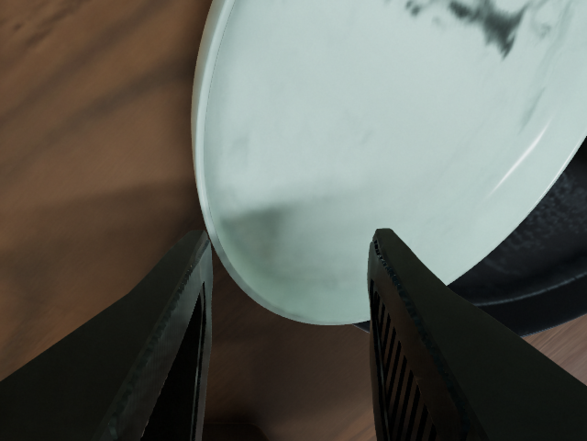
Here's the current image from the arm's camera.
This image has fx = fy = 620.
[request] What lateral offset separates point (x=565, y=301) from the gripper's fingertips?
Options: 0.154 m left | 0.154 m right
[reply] 0.154 m right
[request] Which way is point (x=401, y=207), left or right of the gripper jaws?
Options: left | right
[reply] right
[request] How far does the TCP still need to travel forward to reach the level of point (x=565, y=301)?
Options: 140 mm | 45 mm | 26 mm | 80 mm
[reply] 140 mm
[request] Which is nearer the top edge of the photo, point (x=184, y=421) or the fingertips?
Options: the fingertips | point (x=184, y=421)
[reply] the fingertips
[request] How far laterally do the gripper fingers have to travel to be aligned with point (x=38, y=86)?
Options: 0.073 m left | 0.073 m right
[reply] 0.073 m left
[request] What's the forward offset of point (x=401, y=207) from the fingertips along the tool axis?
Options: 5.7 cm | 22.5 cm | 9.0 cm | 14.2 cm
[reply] 9.0 cm
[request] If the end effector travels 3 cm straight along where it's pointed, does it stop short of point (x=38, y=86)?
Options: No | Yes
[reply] Yes
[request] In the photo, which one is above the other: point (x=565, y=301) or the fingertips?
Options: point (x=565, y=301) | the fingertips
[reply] the fingertips
